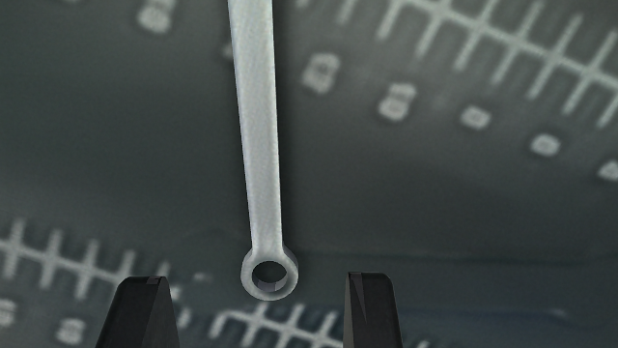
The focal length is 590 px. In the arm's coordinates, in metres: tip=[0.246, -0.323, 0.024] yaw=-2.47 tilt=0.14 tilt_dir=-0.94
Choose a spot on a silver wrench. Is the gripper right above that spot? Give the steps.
Silver wrench: pixel (256, 68)
Where the gripper would land: (275, 167)
Gap right in the image ≈ -0.004 m
Gap up in the image ≈ 0.025 m
Image right, in the arm's axes = (cos(yaw), sin(yaw)) = (cos(-2.47), sin(-2.47)) = (-0.783, -0.622)
Image up, in the arm's axes = (-sin(yaw), cos(yaw)) = (0.622, -0.783)
Move = gap right * image right + gap up * image up = -0.004 * (-0.783, -0.622) + 0.025 * (0.622, -0.783) = (0.019, -0.017) m
New position = tip + move = (0.246, -0.323) + (0.019, -0.017) = (0.265, -0.340) m
Distance to move = sqrt(0.019^2 + (-0.017)^2) = 0.025 m
Lined up (within 0.02 m)? 0.025 >= 0.02, so no
